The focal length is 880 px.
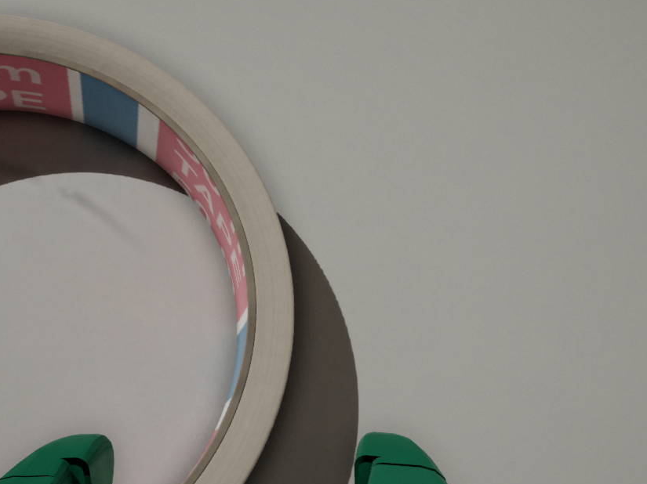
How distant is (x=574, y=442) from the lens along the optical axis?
0.152 meters

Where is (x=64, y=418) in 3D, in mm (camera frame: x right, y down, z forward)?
(-41, 28, 139)

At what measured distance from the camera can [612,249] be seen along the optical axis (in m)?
0.164

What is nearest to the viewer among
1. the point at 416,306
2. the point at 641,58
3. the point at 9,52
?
the point at 9,52

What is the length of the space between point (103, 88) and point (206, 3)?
0.120 ft

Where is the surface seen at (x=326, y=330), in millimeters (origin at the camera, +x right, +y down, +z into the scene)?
(1, 15, 150)

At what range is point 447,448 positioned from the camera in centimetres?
14.8

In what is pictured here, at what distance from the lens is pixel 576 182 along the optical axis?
16.6 cm

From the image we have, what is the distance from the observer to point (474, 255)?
0.520 feet

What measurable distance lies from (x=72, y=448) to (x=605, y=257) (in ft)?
0.346

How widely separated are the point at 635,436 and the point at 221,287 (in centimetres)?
7.7

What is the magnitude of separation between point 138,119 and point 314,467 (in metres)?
0.063

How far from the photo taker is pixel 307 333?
0.149m

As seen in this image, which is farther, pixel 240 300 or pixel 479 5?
pixel 479 5

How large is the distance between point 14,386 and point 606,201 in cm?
11.1

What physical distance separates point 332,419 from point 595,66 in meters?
0.088

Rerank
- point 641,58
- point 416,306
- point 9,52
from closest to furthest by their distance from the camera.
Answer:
point 9,52 → point 416,306 → point 641,58

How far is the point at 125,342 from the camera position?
0.144m

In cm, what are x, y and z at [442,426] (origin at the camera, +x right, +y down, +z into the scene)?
(2.0, 3.1, 14.9)

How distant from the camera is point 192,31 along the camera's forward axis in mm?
161

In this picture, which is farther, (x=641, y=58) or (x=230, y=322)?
(x=641, y=58)

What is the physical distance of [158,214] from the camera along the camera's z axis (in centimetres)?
15.1

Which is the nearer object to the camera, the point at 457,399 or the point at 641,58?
the point at 457,399
